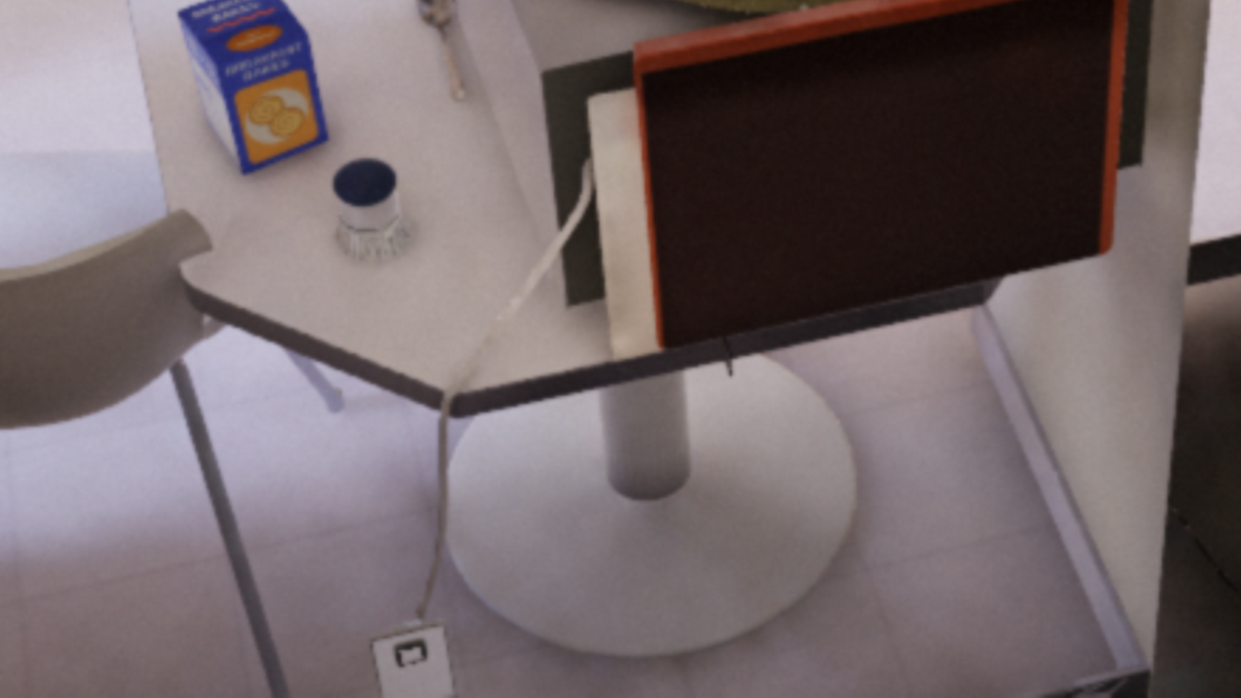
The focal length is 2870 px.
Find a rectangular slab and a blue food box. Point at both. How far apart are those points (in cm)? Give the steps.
Rectangular slab: pixel (982, 72), depth ≈ 242.5 cm
Blue food box: pixel (253, 35), depth ≈ 263.9 cm
Gap in the image plane ≈ 66.5 cm
Depth gap = 263.9 − 242.5 = 21.4 cm
Straight-line distance = √(gap in the image plane² + depth gap²) = √(66.5² + 21.4²) = 69.9 cm
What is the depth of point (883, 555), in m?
3.26
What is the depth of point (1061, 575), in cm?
323.8
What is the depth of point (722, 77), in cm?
234.3
